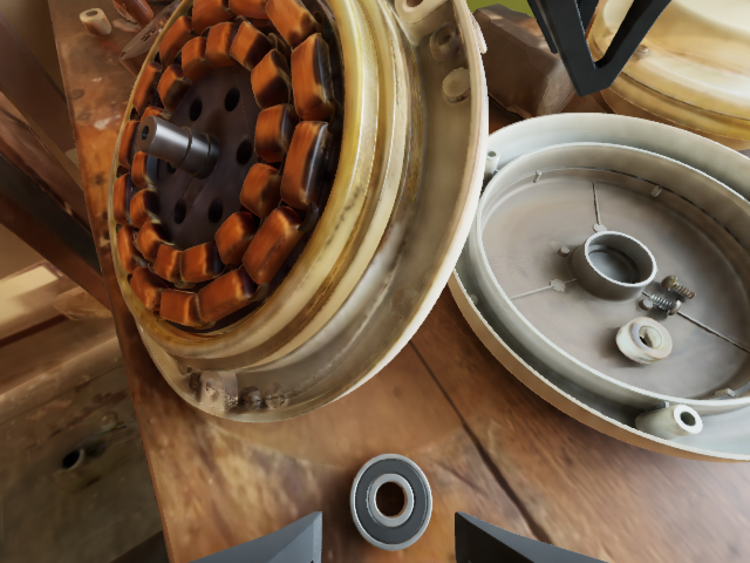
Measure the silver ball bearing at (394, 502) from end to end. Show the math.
Real size ≈ 3.2 cm
Opposite edges: (350, 502), (432, 502)
Size in pixels = 432 - 350 = 82 px
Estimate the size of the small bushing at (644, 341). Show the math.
Real size ≈ 2.2 cm
Opposite edges: (628, 357), (661, 325)
Size in pixels = √((661 - 628)² + (357 - 325)²) = 46 px
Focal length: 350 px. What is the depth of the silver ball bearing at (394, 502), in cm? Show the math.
Depth = focal length × real size / size in pixels = 350 × 3.2 / 82 = 13.7 cm
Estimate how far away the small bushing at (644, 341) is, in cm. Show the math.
Depth = focal length × real size / size in pixels = 350 × 2.2 / 46 = 16.7 cm
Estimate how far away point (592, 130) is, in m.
0.23
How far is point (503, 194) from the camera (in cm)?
21.9
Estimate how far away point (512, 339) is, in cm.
16.0
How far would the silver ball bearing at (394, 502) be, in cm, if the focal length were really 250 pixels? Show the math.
Depth = focal length × real size / size in pixels = 250 × 3.2 / 82 = 9.8 cm
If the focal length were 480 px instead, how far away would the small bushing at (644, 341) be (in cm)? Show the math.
Depth = focal length × real size / size in pixels = 480 × 2.2 / 46 = 23.0 cm
